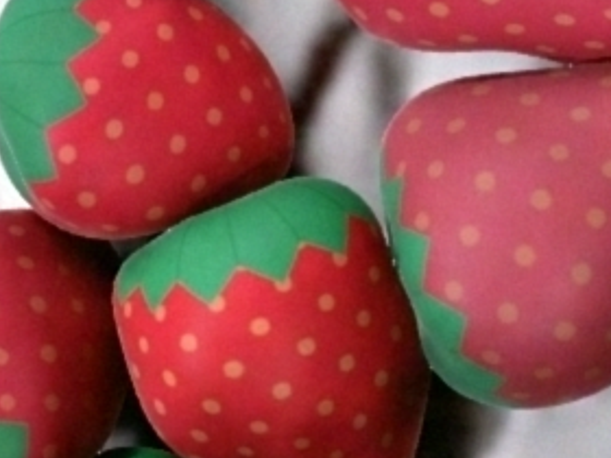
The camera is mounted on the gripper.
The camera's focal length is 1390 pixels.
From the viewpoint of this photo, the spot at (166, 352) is 141mm away.
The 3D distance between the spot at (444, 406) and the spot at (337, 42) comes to 45mm.
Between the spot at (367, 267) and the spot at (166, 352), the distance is 22mm.
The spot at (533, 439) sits 162mm from the camera.
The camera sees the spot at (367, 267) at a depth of 144mm.
